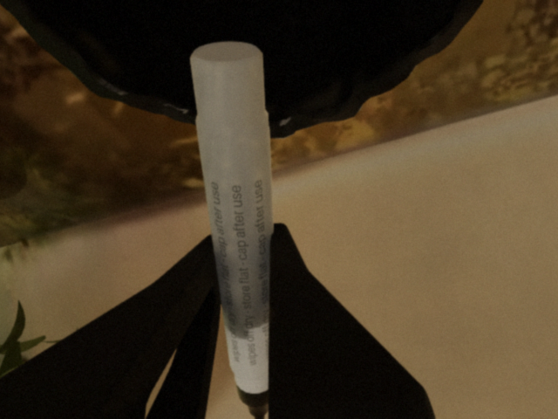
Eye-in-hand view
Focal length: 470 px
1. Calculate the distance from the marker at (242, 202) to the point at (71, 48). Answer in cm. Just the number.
23.2
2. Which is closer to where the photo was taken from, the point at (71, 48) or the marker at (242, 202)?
marker at (242, 202)
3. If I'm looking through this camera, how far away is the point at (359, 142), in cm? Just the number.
69.3
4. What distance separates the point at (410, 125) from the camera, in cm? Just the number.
66.3
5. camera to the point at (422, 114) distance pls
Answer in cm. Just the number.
64.7
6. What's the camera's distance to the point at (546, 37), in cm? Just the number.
54.6
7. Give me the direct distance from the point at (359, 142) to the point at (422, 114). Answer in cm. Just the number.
9.9
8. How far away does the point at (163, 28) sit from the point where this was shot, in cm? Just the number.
33.3
